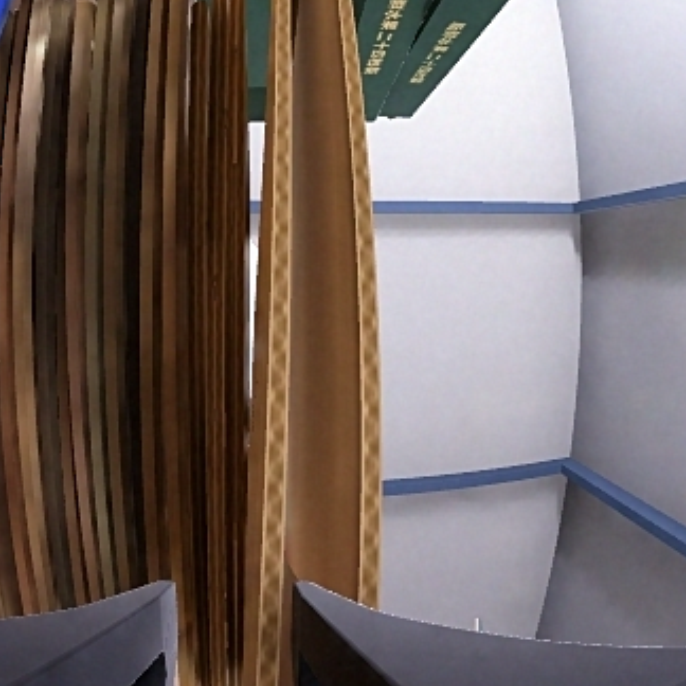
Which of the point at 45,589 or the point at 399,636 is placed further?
the point at 45,589

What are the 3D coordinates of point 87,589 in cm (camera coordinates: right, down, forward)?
(-12.4, 13.5, 25.1)

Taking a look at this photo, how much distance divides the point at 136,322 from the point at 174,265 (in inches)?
1.35

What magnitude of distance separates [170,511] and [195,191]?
0.142 m

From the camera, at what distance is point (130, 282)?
8.92 inches

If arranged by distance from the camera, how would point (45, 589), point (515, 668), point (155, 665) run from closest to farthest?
point (515, 668) < point (155, 665) < point (45, 589)

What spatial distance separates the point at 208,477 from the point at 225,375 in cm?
4.8

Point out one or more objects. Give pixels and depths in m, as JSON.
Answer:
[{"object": "flat brown carton", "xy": [147, 320], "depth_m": 0.214}, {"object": "brown shipping carton", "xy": [240, 223], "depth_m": 0.240}]

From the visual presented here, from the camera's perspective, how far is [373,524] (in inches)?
4.07

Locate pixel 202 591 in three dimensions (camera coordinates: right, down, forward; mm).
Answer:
(-66, 131, 264)

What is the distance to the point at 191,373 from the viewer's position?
0.242 meters

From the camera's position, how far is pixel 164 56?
0.205 metres

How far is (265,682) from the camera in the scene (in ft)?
0.303

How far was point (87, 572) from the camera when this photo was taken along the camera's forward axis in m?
0.245

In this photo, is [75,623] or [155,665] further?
[155,665]

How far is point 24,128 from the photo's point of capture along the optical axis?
205mm

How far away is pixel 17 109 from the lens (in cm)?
20.6

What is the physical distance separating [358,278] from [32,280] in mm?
176
